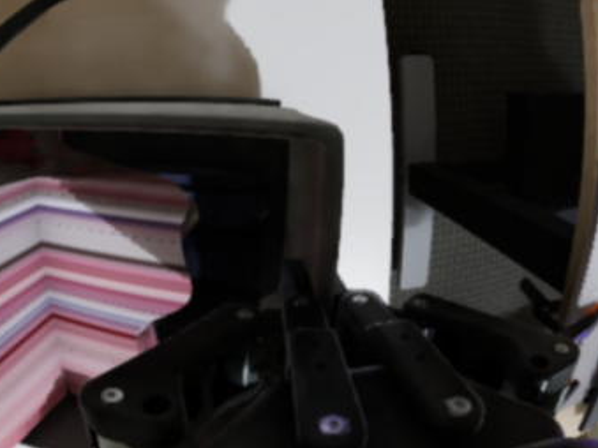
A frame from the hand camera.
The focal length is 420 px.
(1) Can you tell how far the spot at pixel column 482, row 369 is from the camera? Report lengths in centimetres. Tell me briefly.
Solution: I'd say 12.1 cm.
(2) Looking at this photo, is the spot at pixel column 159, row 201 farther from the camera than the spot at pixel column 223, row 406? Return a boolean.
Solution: True
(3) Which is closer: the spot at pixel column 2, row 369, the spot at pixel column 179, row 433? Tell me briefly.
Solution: Going with the spot at pixel column 179, row 433.
